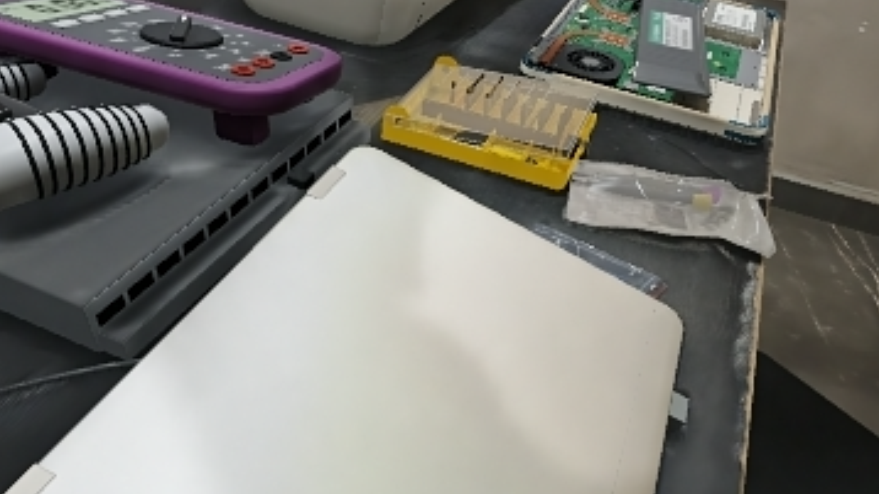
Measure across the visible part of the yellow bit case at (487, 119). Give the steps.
Real size ≈ 16.1 cm
Edge pixels: (400, 100), (591, 142)
Apparent size = √((591 - 400)² + (142 - 100)²) = 196 px
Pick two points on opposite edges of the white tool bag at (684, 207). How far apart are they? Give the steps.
Real size ≈ 14.8 cm
Edge pixels: (569, 187), (768, 222)
Apparent size = √((768 - 569)² + (222 - 187)²) = 202 px
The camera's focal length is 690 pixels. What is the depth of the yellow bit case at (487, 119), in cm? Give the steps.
Depth = focal length · real size / apparent size = 690 · 16.1 / 196 = 56.7 cm
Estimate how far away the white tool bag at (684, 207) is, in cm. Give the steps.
Depth = focal length · real size / apparent size = 690 · 14.8 / 202 = 50.6 cm
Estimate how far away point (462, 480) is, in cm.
30.2
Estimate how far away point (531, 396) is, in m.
0.35
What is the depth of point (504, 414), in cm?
33.4
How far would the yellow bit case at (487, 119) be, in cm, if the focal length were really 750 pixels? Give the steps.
Depth = focal length · real size / apparent size = 750 · 16.1 / 196 = 61.6 cm
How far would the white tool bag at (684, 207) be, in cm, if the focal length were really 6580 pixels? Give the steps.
Depth = focal length · real size / apparent size = 6580 · 14.8 / 202 = 482.1 cm
